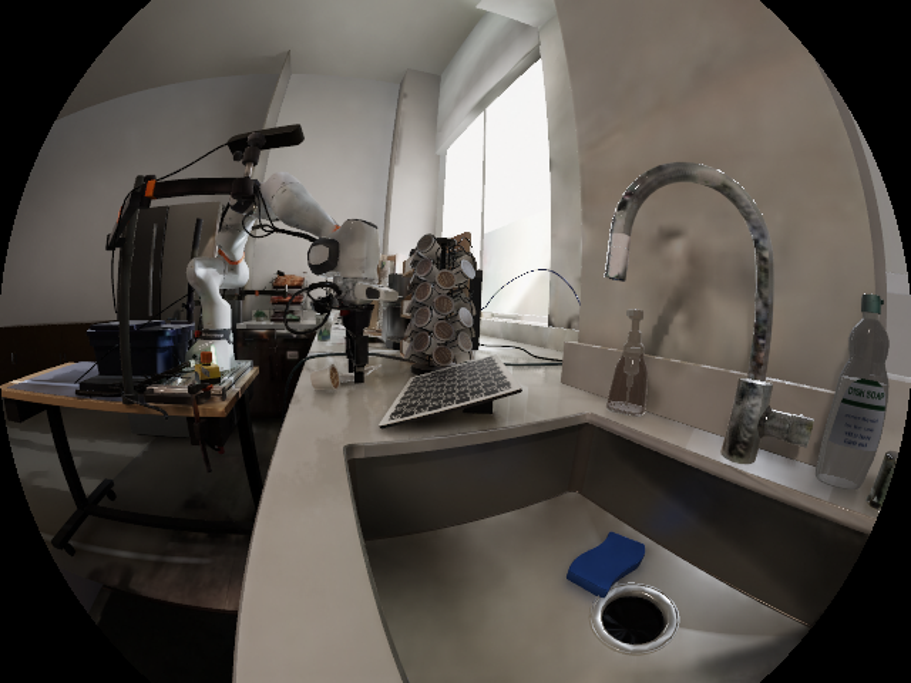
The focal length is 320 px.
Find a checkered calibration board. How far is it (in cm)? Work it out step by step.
Pixel: (449, 393)
Edges: (391, 405), (510, 373)
Size in the image = sqrt((510 - 391)^2 + (405 - 373)^2) = 123 px
Real size: about 20.0 cm
Depth = focal length * real size / size in the image = 320 * 20.0 / 123 = 52.0 cm
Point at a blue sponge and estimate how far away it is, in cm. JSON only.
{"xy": [617, 551], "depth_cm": 33.5}
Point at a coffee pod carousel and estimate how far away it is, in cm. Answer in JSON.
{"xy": [439, 241], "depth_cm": 74.4}
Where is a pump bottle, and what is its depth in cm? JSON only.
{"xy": [628, 384], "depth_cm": 47.9}
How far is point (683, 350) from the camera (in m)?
0.450
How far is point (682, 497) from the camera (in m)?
0.326
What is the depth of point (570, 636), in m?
0.221
